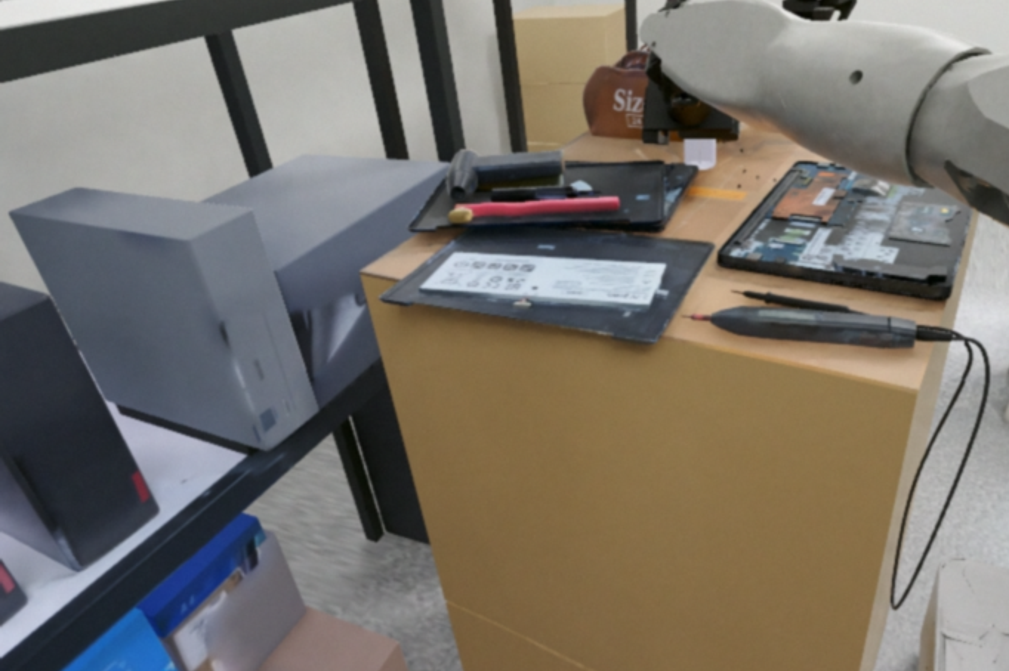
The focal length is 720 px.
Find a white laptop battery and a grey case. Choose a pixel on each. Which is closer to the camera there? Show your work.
White laptop battery: pixel (468, 281), depth ≈ 70.6 cm
Grey case: pixel (147, 342), depth ≈ 82.1 cm
Depths: 70.6 < 82.1
Closer: white laptop battery
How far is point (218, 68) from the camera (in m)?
1.27
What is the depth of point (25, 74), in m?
0.62
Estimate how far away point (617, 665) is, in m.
0.89
